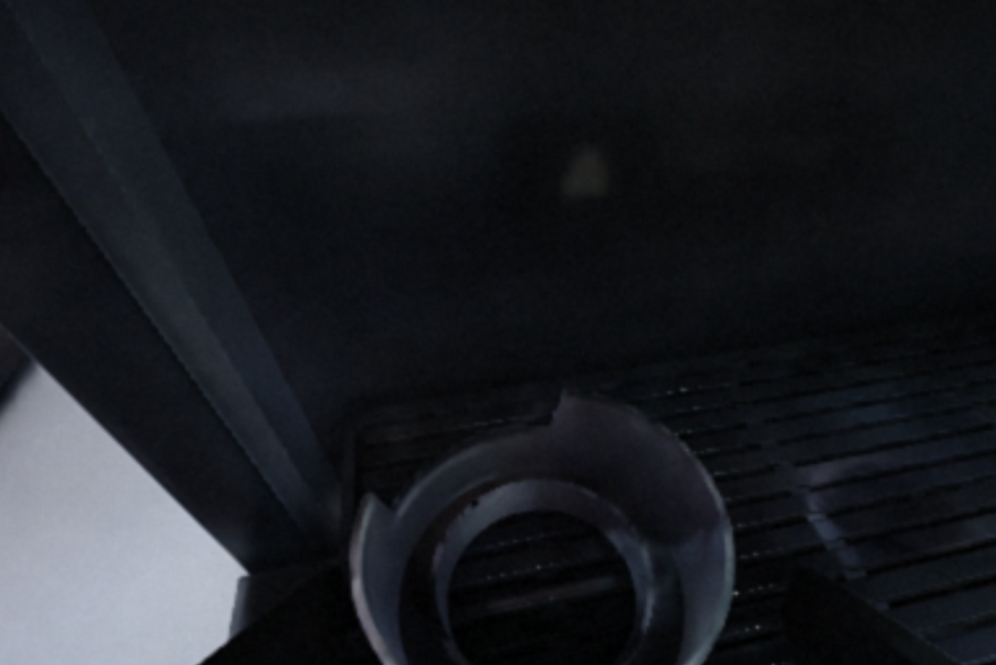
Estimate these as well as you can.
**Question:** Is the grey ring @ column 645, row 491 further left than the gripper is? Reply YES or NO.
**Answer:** NO.

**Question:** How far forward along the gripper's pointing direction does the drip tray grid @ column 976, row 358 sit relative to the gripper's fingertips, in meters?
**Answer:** 0.096 m or so.

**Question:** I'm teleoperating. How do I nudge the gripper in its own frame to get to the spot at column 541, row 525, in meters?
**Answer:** You'd move 0.005 m left, 0.014 m down and 0.033 m forward.

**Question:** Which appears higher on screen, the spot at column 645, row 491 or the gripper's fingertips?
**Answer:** In the image, the spot at column 645, row 491 appears higher than the gripper's fingertips.

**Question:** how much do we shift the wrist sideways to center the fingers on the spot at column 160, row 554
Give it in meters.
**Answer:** That's 0.151 m left.

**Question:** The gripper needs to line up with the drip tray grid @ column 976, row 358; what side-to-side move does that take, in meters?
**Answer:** Something like 0.151 m right.

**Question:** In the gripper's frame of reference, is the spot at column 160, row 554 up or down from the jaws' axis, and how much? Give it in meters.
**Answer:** It's 0.063 m down in the gripper's frame.

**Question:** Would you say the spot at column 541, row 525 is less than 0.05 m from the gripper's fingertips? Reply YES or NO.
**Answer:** YES.

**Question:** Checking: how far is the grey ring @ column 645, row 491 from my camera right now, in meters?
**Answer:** Somewhere near 0.128 m.

